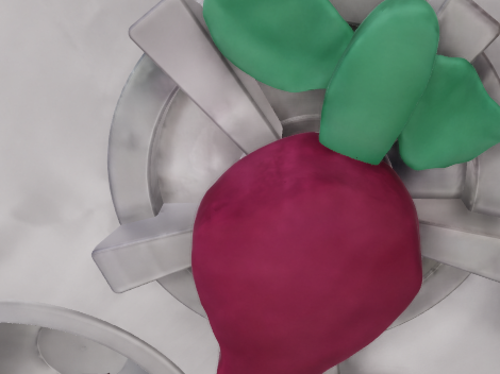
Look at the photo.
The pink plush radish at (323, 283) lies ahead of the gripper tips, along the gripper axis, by 0.015 meters.
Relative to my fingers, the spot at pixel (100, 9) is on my left.
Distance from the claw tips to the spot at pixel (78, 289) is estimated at 0.122 meters.
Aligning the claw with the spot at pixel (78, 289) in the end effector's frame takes 0.091 meters to the left and 0.032 meters down.
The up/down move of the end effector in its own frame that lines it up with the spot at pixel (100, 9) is 0.068 meters up.
